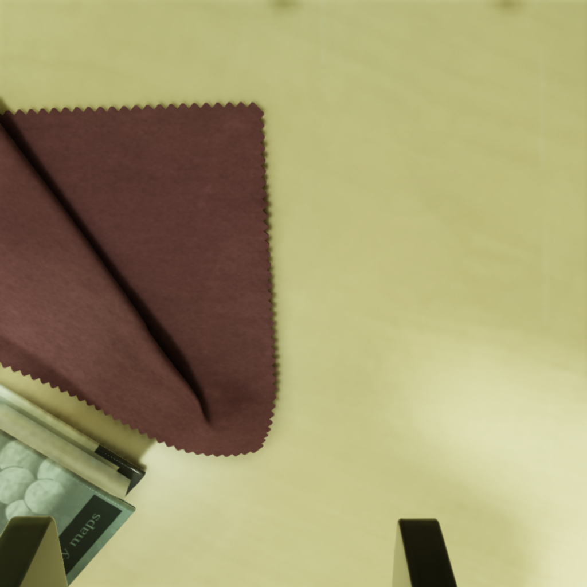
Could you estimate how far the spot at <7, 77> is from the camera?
The z-distance from the camera to the spot at <7, 77> is 21.8 cm.
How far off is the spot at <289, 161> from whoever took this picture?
The depth of the spot at <289, 161> is 22.9 cm.
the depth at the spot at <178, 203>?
In camera coordinates, the spot at <178, 203> has a depth of 23.4 cm.
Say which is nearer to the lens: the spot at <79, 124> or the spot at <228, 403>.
The spot at <79, 124> and the spot at <228, 403> differ in depth, and the closer of them is the spot at <79, 124>.
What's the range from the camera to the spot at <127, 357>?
The spot at <127, 357> is at a depth of 25.3 cm.
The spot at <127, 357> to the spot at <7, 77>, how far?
In the real scene, the spot at <127, 357> and the spot at <7, 77> are separated by 11.1 cm, point to point.
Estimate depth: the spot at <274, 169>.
Measured from the camera, the spot at <274, 169> is 23.0 cm away.
